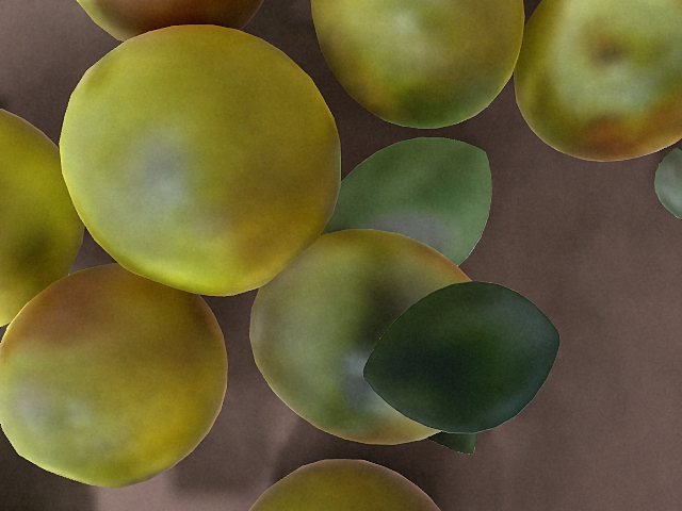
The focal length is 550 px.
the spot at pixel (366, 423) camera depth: 7.6 cm.
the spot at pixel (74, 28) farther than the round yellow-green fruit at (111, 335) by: 3.2 cm.
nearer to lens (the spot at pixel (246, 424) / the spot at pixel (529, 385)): The spot at pixel (529, 385).
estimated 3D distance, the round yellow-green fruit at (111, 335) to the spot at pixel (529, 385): 5.5 cm.
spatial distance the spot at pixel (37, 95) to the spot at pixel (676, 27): 10.9 cm.
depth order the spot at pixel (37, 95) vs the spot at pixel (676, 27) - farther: The spot at pixel (37, 95).
